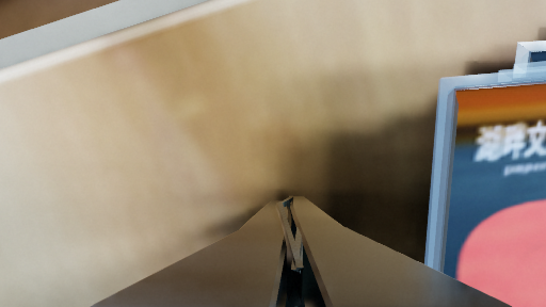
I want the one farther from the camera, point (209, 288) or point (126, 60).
point (126, 60)
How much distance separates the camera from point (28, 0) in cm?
35.9
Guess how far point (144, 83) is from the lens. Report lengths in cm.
13.2
